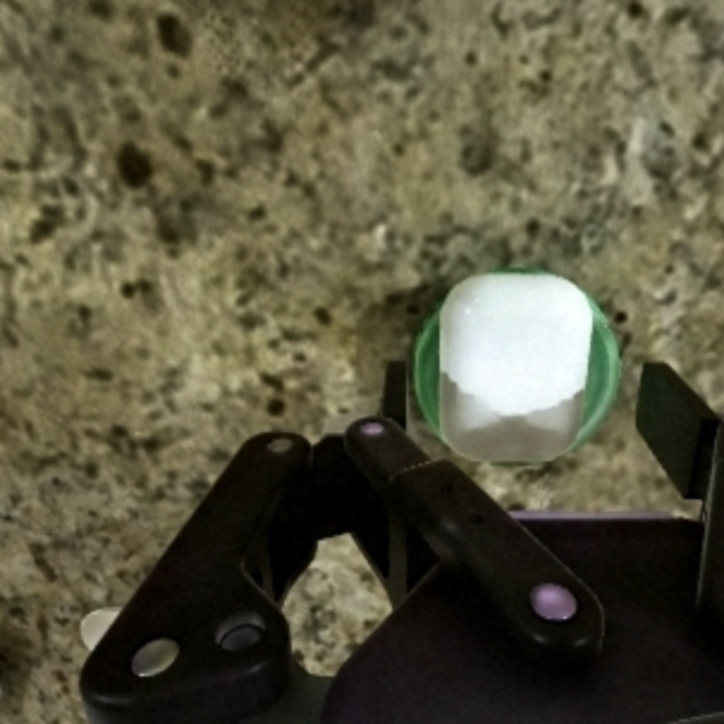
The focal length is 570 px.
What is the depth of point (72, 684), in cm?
25.4
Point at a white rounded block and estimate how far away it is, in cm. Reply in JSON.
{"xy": [526, 381], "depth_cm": 16.2}
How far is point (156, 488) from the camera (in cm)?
21.9
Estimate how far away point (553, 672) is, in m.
0.07
